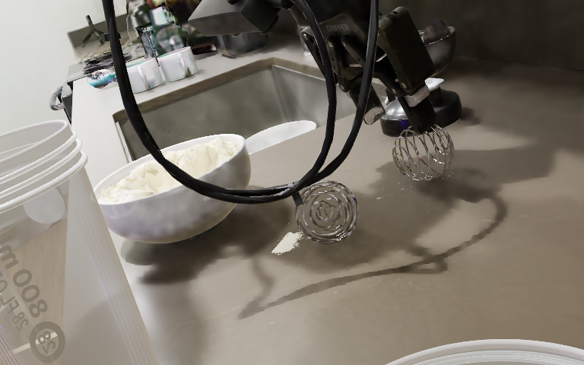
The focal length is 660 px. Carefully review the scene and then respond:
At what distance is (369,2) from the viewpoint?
1.676 feet

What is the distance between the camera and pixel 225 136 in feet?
2.32

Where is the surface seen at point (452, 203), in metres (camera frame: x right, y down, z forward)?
(0.134, 0.018, 0.551)

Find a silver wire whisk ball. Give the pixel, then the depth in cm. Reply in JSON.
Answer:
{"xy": [341, 185], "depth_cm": 53.4}

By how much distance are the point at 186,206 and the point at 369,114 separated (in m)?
0.19

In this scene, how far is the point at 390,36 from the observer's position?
0.48m

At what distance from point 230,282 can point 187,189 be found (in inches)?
3.92

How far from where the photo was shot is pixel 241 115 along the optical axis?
1.60 meters

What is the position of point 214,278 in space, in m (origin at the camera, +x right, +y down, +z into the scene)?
(-0.065, 0.081, 0.554)

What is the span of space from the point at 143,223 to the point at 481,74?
514 mm

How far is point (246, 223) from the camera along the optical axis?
0.65 meters

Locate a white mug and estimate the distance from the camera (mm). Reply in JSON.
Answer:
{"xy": [177, 65], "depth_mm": 1626}

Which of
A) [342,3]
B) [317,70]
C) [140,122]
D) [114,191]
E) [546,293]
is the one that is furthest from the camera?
[317,70]

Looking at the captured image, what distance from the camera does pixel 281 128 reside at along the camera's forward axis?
1464 millimetres

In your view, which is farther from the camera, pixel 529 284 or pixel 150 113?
pixel 150 113

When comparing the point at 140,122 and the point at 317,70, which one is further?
the point at 317,70

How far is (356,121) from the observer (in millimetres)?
437

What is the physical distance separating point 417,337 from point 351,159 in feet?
1.15

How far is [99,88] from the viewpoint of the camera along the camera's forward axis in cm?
194.2
